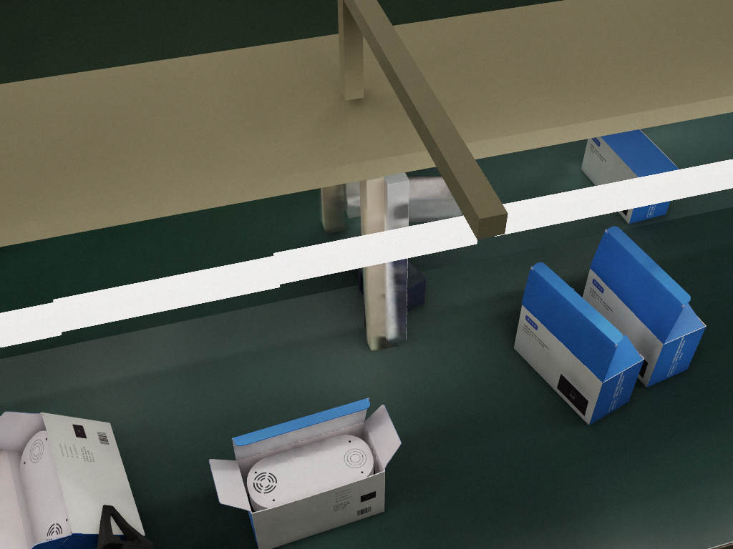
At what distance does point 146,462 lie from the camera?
1.21m

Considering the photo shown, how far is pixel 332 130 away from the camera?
1125 millimetres

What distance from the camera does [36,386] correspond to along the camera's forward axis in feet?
4.29

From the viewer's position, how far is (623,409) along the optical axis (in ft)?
4.17

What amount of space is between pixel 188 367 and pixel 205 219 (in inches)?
14.20

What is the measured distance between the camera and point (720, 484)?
117.8 centimetres

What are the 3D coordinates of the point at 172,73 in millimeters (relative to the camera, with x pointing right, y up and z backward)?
(-289, 300, -1229)

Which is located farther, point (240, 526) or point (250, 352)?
point (250, 352)

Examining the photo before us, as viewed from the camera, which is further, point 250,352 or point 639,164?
point 639,164

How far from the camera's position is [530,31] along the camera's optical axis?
130.9 centimetres

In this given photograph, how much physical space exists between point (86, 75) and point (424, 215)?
649 mm

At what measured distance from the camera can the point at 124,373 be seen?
132.5cm

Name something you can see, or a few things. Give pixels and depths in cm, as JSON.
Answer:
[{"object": "wooden rack post", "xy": [380, 323], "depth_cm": 130.7}]

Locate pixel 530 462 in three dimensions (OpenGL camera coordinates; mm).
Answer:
(239, -274, -1206)

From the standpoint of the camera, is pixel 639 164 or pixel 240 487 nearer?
pixel 240 487

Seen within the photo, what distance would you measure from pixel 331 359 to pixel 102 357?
1.229 feet

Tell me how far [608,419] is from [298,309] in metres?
0.54

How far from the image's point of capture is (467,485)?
1.18 meters
